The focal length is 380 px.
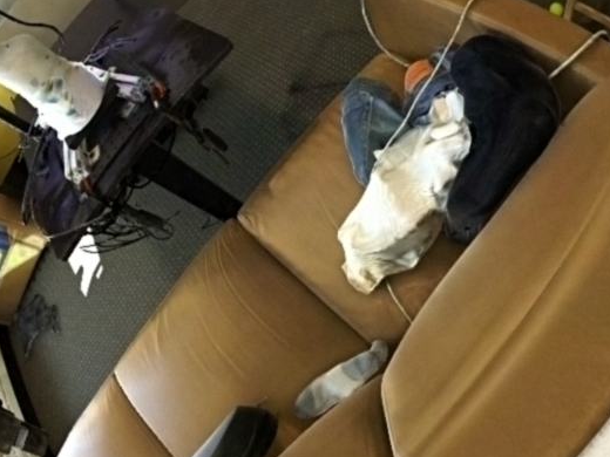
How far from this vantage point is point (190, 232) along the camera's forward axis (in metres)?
1.558

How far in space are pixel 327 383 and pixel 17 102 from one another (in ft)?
4.925

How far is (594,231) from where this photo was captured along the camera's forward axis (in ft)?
0.850

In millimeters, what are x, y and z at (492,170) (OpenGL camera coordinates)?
(272, 85, -502)

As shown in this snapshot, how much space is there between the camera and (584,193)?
28.3cm

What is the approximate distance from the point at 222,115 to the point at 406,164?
1.243 m

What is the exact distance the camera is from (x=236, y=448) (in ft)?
1.893

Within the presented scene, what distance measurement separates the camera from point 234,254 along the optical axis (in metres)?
0.870

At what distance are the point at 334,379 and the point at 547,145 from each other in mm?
557

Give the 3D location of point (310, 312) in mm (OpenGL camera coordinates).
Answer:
(10, -177, -788)

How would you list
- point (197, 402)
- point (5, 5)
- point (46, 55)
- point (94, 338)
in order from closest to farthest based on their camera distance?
point (5, 5) < point (46, 55) < point (197, 402) < point (94, 338)

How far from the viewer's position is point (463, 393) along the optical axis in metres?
0.280

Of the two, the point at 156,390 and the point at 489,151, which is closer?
the point at 489,151

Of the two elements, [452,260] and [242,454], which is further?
[452,260]

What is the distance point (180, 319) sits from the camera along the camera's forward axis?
2.827 feet

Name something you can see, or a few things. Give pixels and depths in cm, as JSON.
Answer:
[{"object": "dark rag", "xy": [49, 324], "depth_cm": 177.7}, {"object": "dark navy clothing", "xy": [502, 132], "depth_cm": 49.0}, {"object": "white cloth", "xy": [400, 220], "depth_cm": 64.2}]

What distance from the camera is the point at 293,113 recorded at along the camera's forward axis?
1.531m

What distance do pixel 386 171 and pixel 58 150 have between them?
0.816 metres
